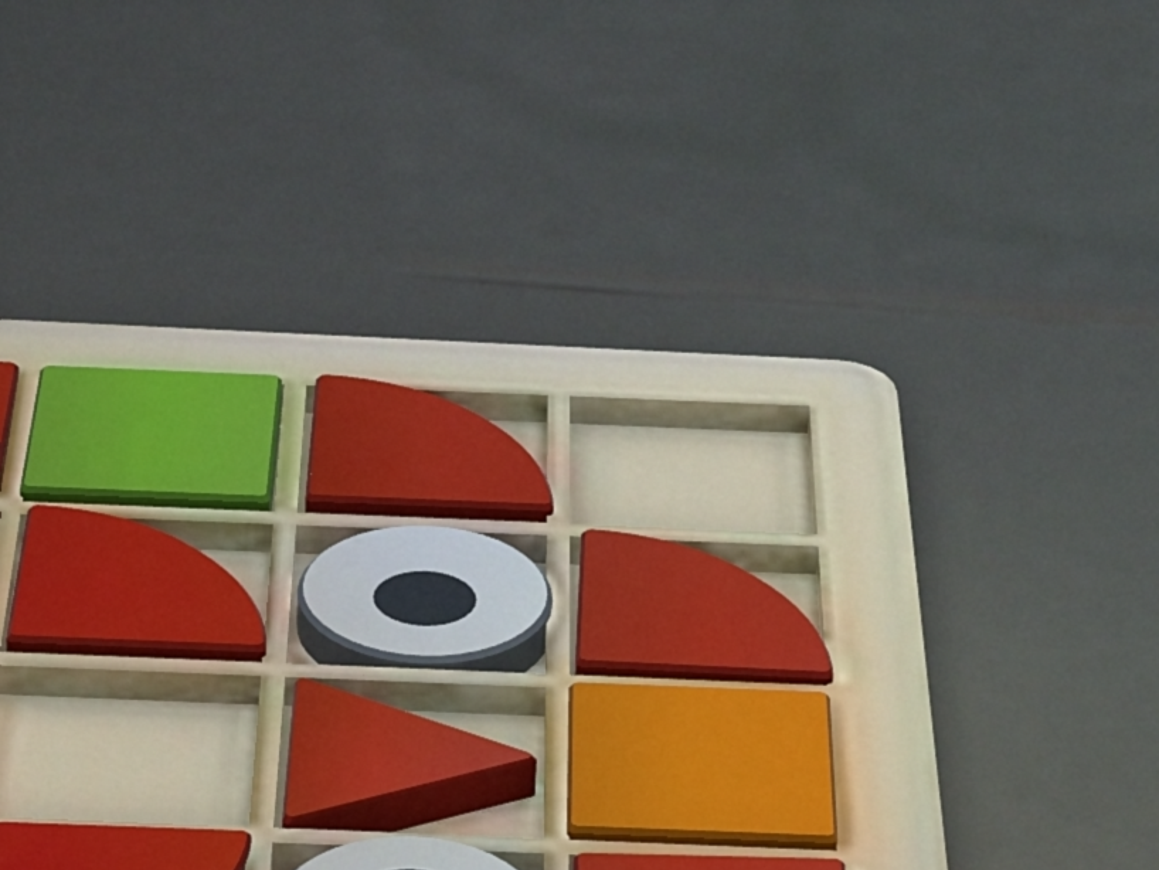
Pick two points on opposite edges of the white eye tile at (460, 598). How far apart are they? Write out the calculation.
True size ≈ 2.6 cm
Endpoints: (297, 592), (552, 602)
Size in the image = √((552 - 297)² + (602 - 592)²) = 255 px
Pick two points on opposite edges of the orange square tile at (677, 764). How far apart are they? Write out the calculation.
True size ≈ 2.6 cm
Endpoints: (567, 760), (834, 771)
Size in the image = √((834 - 567)² + (771 - 760)²) = 267 px
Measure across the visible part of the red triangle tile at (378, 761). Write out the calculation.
True size ≈ 2.4 cm
Endpoints: (287, 753), (535, 775)
Size in the image = √((535 - 287)² + (775 - 753)²) = 249 px
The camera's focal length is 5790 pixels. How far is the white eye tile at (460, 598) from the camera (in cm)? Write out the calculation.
Depth = focal length · true size / size in the image = 5790 · 2.6 / 255 = 59.0 cm
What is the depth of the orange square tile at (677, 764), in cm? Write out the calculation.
Depth = focal length · true size / size in the image = 5790 · 2.6 / 267 = 56.4 cm
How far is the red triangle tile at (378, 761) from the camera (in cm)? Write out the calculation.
Depth = focal length · true size / size in the image = 5790 · 2.4 / 249 = 55.8 cm
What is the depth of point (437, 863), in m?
0.55
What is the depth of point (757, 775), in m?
0.56
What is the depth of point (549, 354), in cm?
63.6
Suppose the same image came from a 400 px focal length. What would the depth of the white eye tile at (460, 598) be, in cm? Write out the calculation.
Depth = focal length · true size / size in the image = 400 · 2.6 / 255 = 4.1 cm
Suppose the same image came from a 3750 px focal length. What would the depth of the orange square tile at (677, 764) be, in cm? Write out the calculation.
Depth = focal length · true size / size in the image = 3750 · 2.6 / 267 = 36.5 cm
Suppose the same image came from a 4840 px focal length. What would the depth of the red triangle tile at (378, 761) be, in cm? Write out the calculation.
Depth = focal length · true size / size in the image = 4840 · 2.4 / 249 = 46.7 cm
